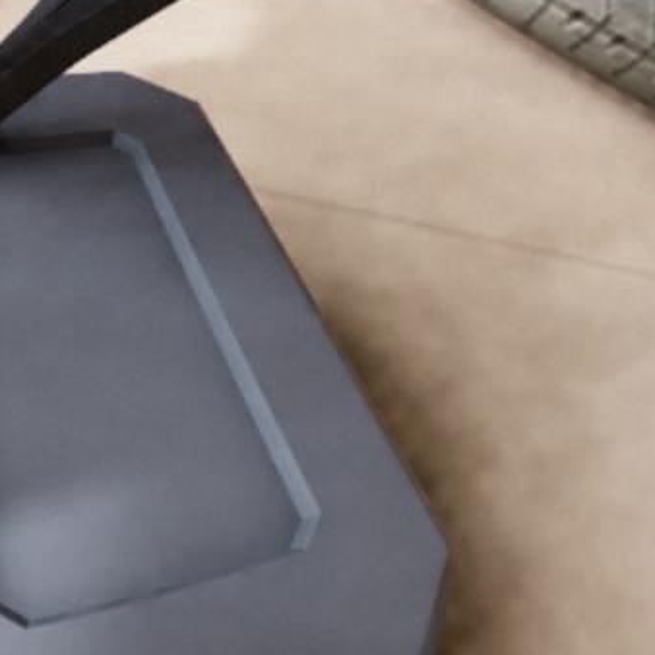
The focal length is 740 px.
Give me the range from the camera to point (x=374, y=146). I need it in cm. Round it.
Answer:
29 cm.
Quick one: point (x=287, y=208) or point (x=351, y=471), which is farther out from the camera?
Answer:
Point (x=287, y=208).
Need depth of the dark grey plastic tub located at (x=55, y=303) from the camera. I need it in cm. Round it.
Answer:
13 cm.
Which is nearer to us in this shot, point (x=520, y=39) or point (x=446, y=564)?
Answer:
Point (x=446, y=564).
